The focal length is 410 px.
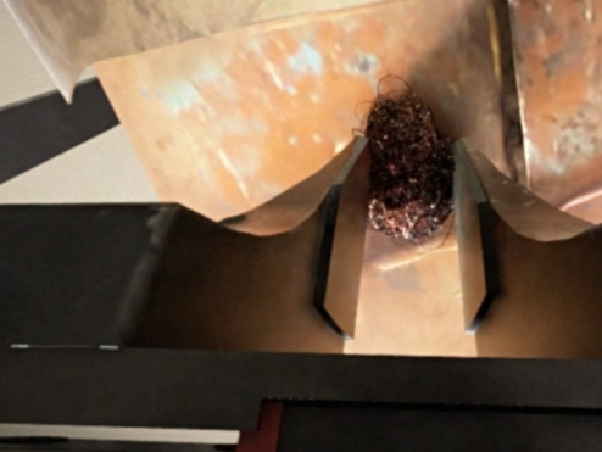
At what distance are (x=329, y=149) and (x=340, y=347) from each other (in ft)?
0.267

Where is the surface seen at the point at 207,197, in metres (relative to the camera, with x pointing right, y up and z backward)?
(-0.036, 0.015, -0.198)

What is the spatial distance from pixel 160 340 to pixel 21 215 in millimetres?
16

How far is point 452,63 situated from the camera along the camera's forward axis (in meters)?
0.136

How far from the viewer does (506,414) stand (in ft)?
0.090

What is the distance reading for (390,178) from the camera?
13.6 centimetres

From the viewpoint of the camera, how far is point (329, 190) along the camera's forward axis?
0.318ft

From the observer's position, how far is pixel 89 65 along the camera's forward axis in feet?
0.581

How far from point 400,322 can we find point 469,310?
0.109 m

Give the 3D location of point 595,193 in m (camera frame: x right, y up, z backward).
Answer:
(0.124, 0.014, -0.146)

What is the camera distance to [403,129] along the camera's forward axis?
129 millimetres

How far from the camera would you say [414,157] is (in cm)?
13.1

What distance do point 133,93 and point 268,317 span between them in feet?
0.477

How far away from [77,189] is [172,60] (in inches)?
46.01

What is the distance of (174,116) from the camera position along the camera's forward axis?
0.590ft

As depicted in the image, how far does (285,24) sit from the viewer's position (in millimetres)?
147

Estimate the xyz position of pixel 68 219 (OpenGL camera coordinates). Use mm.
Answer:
(-18, 1, -41)
